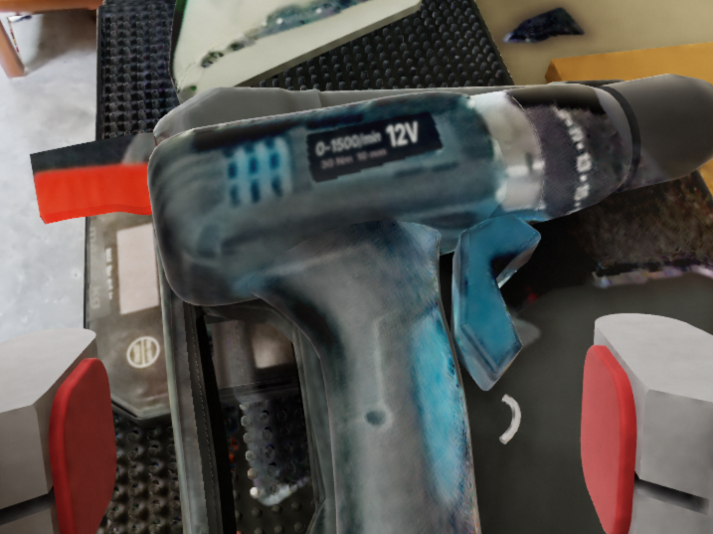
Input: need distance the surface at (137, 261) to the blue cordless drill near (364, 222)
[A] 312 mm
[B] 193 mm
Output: B
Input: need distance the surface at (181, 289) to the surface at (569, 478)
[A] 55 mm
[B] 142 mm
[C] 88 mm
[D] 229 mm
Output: B
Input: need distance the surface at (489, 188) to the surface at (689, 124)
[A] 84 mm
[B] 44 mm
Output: A
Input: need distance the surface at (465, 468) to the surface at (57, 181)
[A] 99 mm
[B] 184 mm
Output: B
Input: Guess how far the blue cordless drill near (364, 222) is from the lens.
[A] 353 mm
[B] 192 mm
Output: B
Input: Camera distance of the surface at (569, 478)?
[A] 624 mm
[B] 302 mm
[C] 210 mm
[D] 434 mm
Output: C
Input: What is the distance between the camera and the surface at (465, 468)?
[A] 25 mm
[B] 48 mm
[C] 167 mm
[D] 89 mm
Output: C
